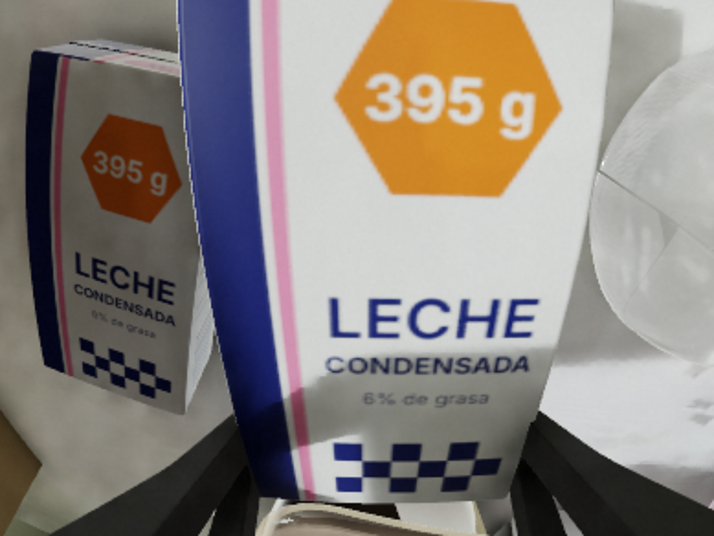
From the look of it, the point at (13, 375) is 21 centimeters from the camera.
The distance between the lens and the point at (193, 410) is 21 centimeters.
Between the point at (177, 320) and the white blue carton at (406, 347), the one that comes first in depth is the white blue carton at (406, 347).
When the point at (224, 155) and the point at (39, 353) are compared by camera distance, the farther is the point at (39, 353).
From the viewpoint of this photo, the point at (127, 43) is 13 centimeters away.
The point at (456, 204) appears at a camera distance of 7 centimeters.
